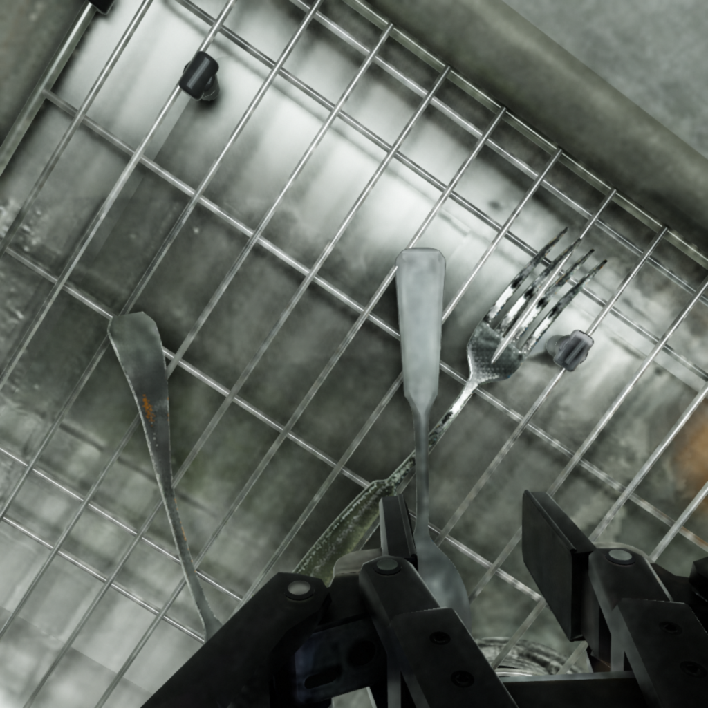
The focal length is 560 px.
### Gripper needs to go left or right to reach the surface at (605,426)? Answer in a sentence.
The surface at (605,426) is positioned to the gripper's right.

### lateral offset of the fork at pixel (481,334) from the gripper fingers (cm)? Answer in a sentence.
The sideways correction needed to align the end effector with the fork at pixel (481,334) is 2.1 cm to the right.

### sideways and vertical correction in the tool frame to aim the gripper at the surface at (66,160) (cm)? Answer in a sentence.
Aligning the claw with the surface at (66,160) in the gripper's frame takes 15.1 cm to the left and 11.9 cm up.

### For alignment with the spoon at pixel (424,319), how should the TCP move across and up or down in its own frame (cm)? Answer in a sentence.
The sideways and vertical offset from the gripper's axis to the spoon at pixel (424,319) is 0.3 cm to the left and 5.4 cm up.

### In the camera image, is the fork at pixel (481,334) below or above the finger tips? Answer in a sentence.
The fork at pixel (481,334) appears above the finger tips in the camera image.

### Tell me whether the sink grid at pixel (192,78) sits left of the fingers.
yes

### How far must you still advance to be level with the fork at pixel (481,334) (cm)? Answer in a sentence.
Looking down the gripper's axis, the fingertips are behind the fork at pixel (481,334) by 7.3 cm.

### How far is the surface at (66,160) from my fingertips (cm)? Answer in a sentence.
The Euclidean distance from the gripper fingertips to the surface at (66,160) is 21.3 cm.

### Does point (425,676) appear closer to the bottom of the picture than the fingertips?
Yes.

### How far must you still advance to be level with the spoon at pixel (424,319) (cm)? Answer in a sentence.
Measured along the approach axis, the fingertips are short of the spoon at pixel (424,319) by 6.9 cm.

